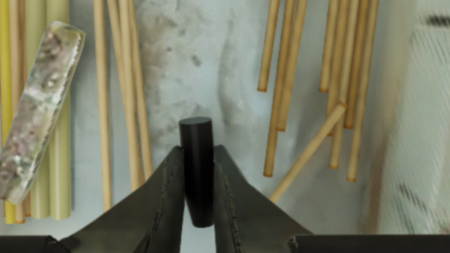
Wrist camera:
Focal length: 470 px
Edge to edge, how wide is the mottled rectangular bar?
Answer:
approximately 13 mm
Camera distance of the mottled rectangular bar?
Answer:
approximately 149 mm
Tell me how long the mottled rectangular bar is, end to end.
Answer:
approximately 63 mm
